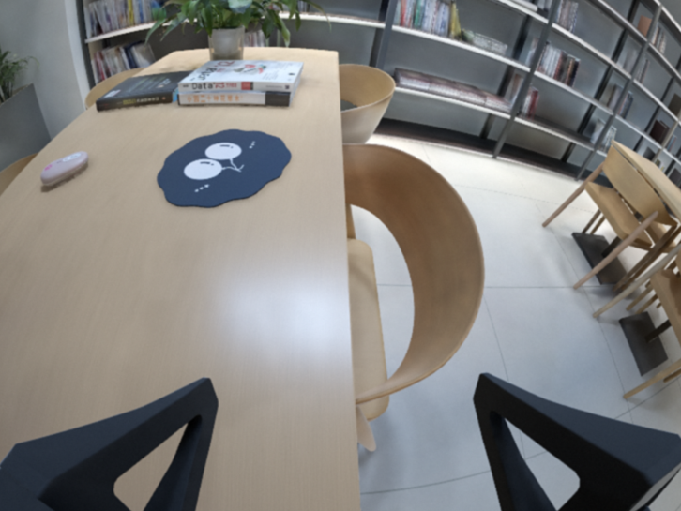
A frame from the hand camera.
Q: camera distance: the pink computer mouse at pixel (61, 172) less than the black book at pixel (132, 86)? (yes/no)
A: yes
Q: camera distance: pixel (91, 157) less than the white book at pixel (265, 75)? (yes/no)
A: yes
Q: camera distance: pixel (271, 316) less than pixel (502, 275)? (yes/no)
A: yes
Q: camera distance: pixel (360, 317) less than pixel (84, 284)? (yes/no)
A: no
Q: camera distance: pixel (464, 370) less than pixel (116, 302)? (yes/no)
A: no
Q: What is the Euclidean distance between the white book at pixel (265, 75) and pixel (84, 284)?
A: 545 millimeters
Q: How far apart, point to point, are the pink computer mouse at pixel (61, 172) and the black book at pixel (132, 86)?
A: 380 millimeters
